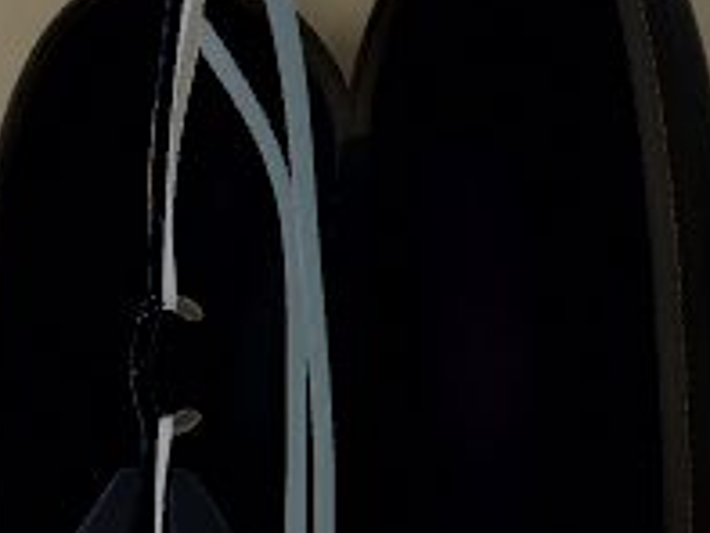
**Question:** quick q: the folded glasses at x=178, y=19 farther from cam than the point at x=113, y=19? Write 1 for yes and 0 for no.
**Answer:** 0

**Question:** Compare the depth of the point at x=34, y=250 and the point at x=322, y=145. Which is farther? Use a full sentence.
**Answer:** Between the point at x=34, y=250 and the point at x=322, y=145, the greater distance from the camera belongs to the point at x=322, y=145.

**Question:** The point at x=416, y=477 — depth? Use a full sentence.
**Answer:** The point at x=416, y=477 has a depth from the camera of 15 cm.

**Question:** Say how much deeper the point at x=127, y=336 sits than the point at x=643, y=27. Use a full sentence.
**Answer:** The depth of the point at x=127, y=336 exceeds that of the point at x=643, y=27 by 6 cm.

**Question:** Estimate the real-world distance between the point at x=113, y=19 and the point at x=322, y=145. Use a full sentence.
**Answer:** In the real scene, the point at x=113, y=19 and the point at x=322, y=145 are separated by 5 cm, point to point.

